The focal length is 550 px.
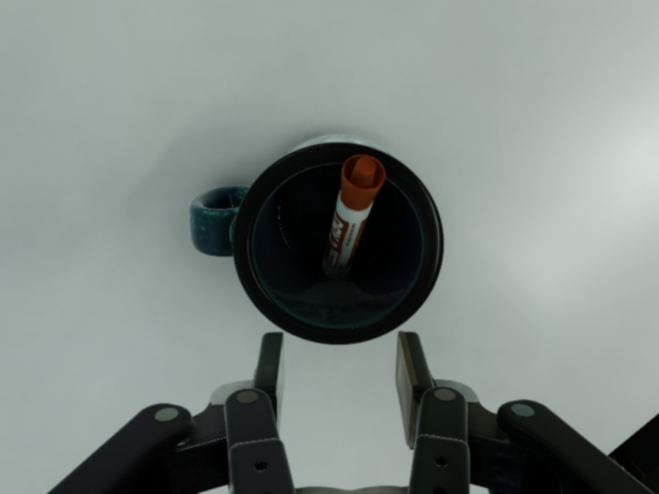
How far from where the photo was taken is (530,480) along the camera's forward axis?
138 millimetres

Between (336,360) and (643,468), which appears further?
(643,468)

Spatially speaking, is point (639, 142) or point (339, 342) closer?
point (339, 342)

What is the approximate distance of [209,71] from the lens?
332mm

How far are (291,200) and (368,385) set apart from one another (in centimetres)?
14.9

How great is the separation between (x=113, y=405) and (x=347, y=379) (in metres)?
0.175

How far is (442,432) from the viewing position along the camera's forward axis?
0.425ft

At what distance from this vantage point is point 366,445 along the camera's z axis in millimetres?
409

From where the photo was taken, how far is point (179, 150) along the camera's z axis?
1.137 ft

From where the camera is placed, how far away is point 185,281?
0.373 metres

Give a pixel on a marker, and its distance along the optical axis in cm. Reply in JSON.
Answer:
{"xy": [344, 246], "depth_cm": 29.6}

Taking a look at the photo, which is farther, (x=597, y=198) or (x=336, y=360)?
(x=336, y=360)

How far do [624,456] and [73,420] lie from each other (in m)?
0.431

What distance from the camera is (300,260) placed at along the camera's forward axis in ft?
1.148

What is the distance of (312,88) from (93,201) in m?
0.160

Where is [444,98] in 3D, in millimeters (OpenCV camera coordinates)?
(70, -90, 334)

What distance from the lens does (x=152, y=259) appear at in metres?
0.368

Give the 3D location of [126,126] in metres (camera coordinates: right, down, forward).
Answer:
(-0.127, -0.076, 0.343)
